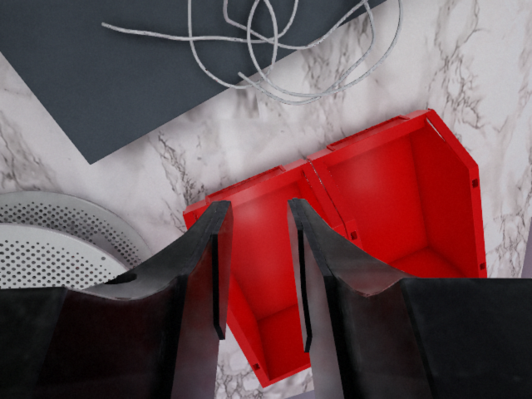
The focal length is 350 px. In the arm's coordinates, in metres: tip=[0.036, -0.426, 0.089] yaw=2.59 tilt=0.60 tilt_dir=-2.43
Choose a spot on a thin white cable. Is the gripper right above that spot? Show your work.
Thin white cable: at (208, 37)
Going straight down, the gripper lands at: (217, 116)
Offset right in the image ≈ -0.004 m
Offset up in the image ≈ 0.062 m
Image right, in the arm's axes = (cos(yaw), sin(yaw)) = (cos(2.59), sin(2.59)) = (-0.852, 0.524)
Image up, in the arm's axes = (-sin(yaw), cos(yaw)) = (-0.524, -0.852)
Move = offset right × image right + offset up × image up = -0.004 × (-0.852, 0.524) + 0.062 × (-0.524, -0.852) = (-0.029, -0.055) m
Target = tip + move = (0.036, -0.426) + (-0.029, -0.055) = (0.007, -0.481) m
Distance to move = √((-0.029)² + (-0.055)²) = 0.062 m
Lined up (within 0.02 m)? 0.062 ≥ 0.02, so no
